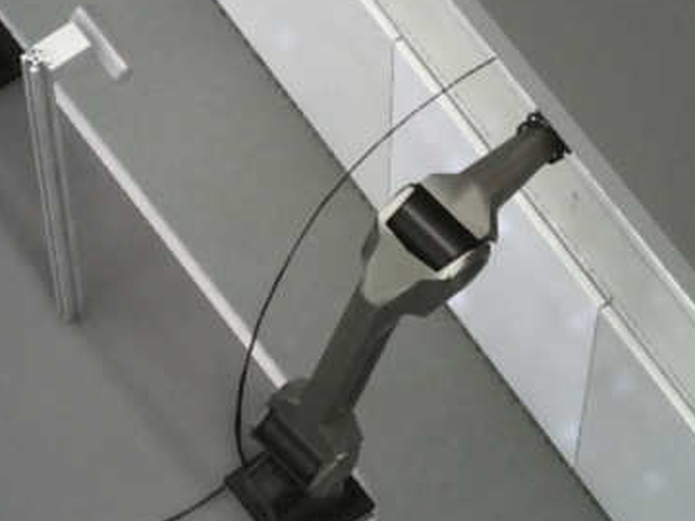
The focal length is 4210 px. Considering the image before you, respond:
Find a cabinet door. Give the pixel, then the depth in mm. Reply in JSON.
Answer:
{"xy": [533, 278], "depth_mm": 4559}

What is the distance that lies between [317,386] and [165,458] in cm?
27.6

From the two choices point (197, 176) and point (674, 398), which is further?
point (197, 176)

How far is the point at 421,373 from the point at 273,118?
0.380 meters

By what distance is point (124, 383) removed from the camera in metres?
4.209

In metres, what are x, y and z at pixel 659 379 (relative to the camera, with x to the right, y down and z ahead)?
(0.324, 0.123, 4.374)

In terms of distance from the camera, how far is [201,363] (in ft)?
13.838

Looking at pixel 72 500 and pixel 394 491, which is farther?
pixel 394 491

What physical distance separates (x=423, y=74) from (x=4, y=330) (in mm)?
577

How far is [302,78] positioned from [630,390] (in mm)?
688

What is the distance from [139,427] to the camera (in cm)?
419.1

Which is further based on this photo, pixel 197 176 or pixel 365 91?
pixel 197 176

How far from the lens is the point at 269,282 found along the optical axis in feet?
16.637

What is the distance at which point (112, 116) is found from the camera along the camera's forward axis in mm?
5155

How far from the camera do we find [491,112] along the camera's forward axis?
172.97 inches

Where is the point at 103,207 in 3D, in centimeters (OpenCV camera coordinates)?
(-24.9, -5.4, 428.3)

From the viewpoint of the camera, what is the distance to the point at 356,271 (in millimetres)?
5077

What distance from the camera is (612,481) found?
4.739 meters
